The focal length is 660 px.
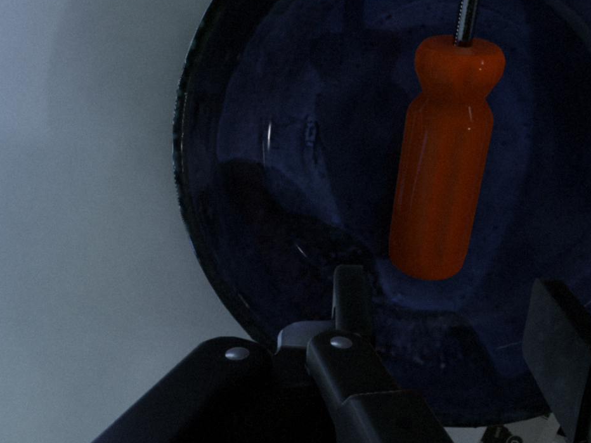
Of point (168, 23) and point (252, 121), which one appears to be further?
point (168, 23)

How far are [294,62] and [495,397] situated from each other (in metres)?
0.145

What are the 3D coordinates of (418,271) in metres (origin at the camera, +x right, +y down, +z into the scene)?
(0.046, 0.019, 0.248)

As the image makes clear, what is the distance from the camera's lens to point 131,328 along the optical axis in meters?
0.303

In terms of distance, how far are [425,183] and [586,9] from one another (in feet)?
0.293

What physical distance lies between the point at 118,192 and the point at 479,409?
0.174m

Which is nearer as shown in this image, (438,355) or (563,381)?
(563,381)

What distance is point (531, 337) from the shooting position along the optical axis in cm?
16.2

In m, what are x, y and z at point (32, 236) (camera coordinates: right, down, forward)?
(-0.119, 0.007, 0.300)

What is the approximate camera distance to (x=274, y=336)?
22.9 centimetres

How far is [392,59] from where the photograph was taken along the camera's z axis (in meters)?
0.260

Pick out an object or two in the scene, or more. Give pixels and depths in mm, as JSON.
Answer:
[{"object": "orange screwdriver", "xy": [428, 205], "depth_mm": 233}]

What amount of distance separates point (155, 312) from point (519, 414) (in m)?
0.161

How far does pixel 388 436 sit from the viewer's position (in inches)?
3.44

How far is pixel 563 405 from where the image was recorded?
13.9 cm

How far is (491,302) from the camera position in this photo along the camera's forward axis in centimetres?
27.0

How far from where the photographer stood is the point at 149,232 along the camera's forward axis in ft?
0.968

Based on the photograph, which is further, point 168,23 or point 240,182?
point 168,23
